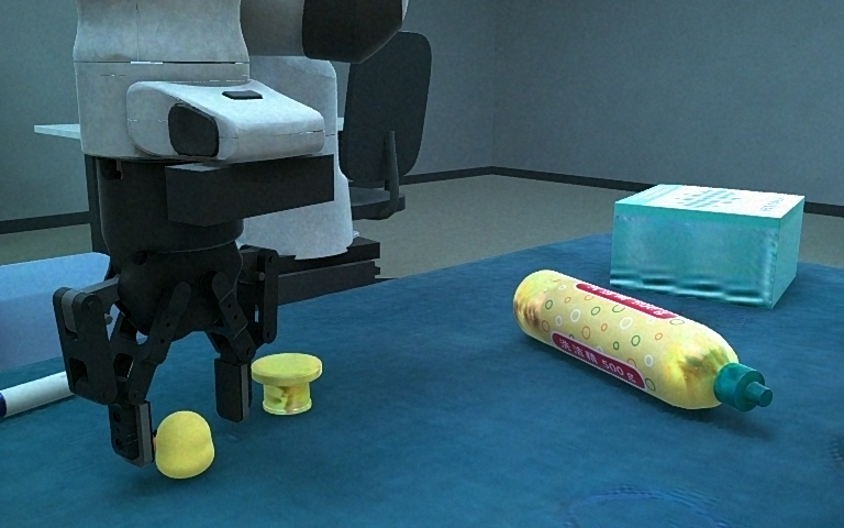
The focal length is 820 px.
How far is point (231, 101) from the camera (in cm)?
39.1
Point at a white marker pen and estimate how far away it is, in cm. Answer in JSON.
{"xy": [26, 395], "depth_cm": 55.5}
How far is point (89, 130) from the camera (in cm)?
40.9
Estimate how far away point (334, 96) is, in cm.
97.0
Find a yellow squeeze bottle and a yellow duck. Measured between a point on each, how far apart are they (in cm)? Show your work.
Yellow squeeze bottle: pixel (635, 333), depth: about 58.0 cm
Yellow duck: pixel (188, 442), depth: about 46.2 cm
Gap across the image: about 28.6 cm
Depth gap = 58.0 - 46.2 = 11.8 cm
Distance = sqrt(gap across the image^2 + depth gap^2) = sqrt(28.6^2 + 11.8^2) = 30.9 cm
